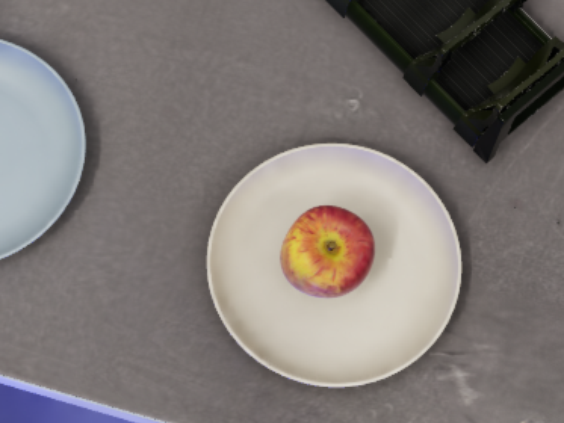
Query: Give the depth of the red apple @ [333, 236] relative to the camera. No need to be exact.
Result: The camera sees the red apple @ [333, 236] at a depth of 1.2 m.
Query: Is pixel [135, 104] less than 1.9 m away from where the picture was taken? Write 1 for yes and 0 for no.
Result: 1
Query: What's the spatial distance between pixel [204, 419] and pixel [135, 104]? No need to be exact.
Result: The estimated distance from pixel [135, 104] to pixel [204, 419] is 0.3 m.
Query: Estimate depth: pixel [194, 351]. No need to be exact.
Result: The camera sees pixel [194, 351] at a depth of 1.2 m.
